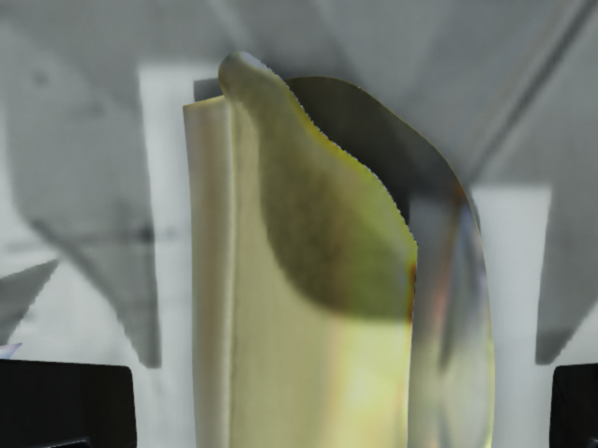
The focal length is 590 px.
axial distance tip to the spot at pixel x=221, y=122 = 0.7 cm
fingertip line-up move for the spot at pixel x=221, y=122 = left: 1.9 cm, up: 4.5 cm
fingertip line-up move for the spot at pixel x=193, y=117 = left: 2.3 cm, up: 4.5 cm
the spot at pixel x=193, y=117 distance along gripper axis = 0.5 cm
